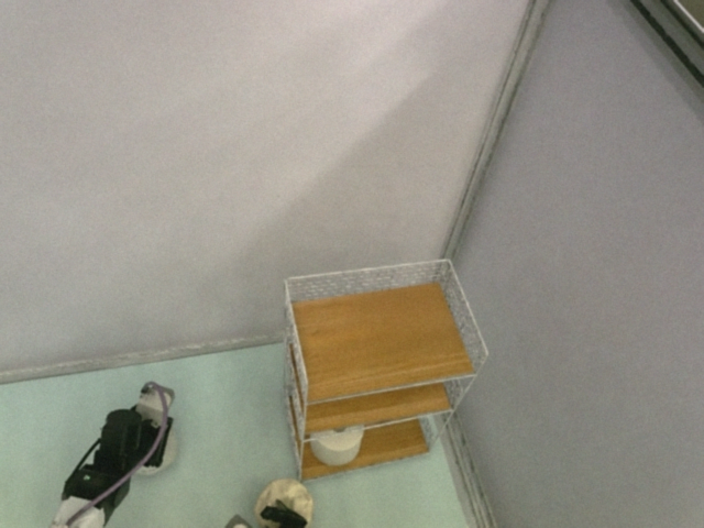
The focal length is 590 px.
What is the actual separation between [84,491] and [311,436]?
494 millimetres

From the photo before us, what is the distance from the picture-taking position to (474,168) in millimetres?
1143

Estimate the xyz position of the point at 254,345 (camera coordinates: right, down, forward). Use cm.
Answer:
(-24.4, 20.5, 148.2)

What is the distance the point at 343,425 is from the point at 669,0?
831mm

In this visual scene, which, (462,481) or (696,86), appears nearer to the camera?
(696,86)

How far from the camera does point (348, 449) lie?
48.21 inches

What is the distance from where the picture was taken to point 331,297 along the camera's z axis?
1078 millimetres

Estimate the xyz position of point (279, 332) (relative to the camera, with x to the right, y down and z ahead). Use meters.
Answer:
(-0.184, 0.175, 1.510)

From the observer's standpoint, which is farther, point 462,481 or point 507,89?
point 462,481

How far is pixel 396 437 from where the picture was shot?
1350 millimetres

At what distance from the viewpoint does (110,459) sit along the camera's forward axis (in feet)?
3.167

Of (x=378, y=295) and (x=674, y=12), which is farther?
(x=378, y=295)

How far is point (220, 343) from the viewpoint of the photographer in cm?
148.5

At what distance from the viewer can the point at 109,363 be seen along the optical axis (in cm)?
141.9

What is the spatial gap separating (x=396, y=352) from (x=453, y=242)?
368mm

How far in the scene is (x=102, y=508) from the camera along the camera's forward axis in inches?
35.52

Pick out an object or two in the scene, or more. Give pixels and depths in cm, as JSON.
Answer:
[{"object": "white wire shelf", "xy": [294, 393], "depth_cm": 114.9}, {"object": "wooden shelf", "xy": [367, 358], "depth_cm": 101.0}]

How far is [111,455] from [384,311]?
514 mm
